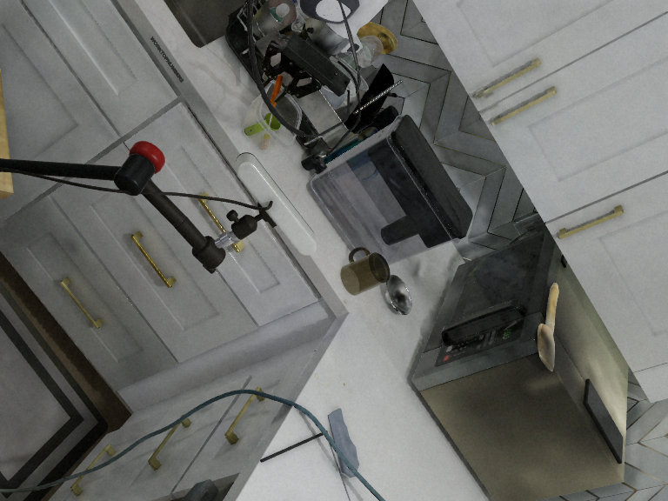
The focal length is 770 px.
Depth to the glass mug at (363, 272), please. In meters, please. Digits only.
1.68
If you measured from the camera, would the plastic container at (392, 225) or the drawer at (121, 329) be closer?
plastic container
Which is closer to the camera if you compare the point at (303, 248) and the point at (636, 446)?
point at (303, 248)
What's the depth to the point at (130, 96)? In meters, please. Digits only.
1.63
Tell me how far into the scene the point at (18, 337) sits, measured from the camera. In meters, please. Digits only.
2.08
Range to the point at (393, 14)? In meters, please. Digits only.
2.00
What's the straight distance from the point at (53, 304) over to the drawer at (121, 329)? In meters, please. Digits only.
0.20
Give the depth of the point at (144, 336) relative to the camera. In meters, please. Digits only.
1.96
